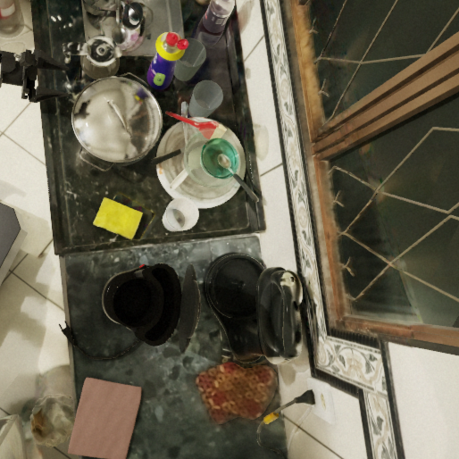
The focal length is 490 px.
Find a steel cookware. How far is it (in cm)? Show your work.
Location: (124, 129)
Opposite edges: (71, 119), (161, 119)
Span in pixels = 161 - 71 = 90 px
Actual span: about 23.2 cm
Distance from the camera = focal length * actual span / span in pixels = 490 * 23.2 / 90 = 126.3 cm
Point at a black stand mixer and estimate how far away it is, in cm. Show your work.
Location: (246, 305)
Opposite edges: (252, 361), (254, 259)
Span in pixels = sqrt((254 - 252)^2 + (361 - 259)^2) = 102 px
Actual span: about 28.6 cm
Distance from the camera = focal length * actual span / span in pixels = 490 * 28.6 / 102 = 137.4 cm
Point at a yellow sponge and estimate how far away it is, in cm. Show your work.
Location: (112, 219)
Opposite edges: (99, 210), (138, 227)
Span in pixels = sqrt((138 - 99)^2 + (227 - 210)^2) = 43 px
Actual span: about 11.5 cm
Distance from the camera = focal length * actual span / span in pixels = 490 * 11.5 / 43 = 131.0 cm
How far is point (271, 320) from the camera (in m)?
1.15
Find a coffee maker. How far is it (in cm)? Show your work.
Location: (145, 294)
Opposite edges: (151, 265), (151, 345)
Span in pixels = 345 - 265 = 80 px
Actual span: about 17.9 cm
Distance from the camera = focal length * actual span / span in pixels = 490 * 17.9 / 80 = 109.6 cm
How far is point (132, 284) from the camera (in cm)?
117.7
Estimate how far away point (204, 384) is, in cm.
135.3
